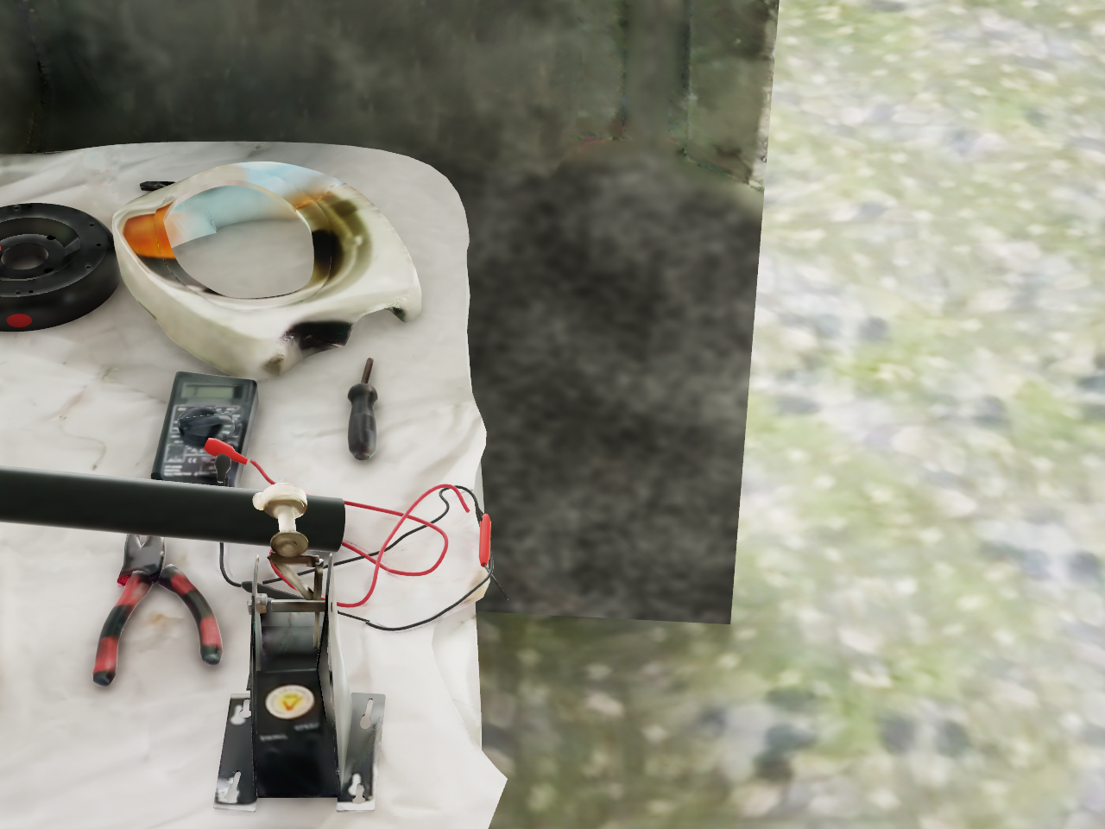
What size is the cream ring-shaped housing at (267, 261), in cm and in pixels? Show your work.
Real span ≈ 23.1 cm
Edge pixels: (148, 311), (382, 214)
Apparent span = √((382 - 148)² + (311 - 214)²) = 253 px
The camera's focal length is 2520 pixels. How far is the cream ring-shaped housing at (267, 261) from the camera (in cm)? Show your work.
Distance from the camera = focal length · real span / apparent span = 2520 · 23.1 / 253 = 230.1 cm
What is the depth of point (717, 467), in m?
2.743
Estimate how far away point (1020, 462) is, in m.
3.121
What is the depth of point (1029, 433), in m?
3.167
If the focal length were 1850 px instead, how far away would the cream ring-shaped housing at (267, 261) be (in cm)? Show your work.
Distance from the camera = focal length · real span / apparent span = 1850 · 23.1 / 253 = 168.9 cm
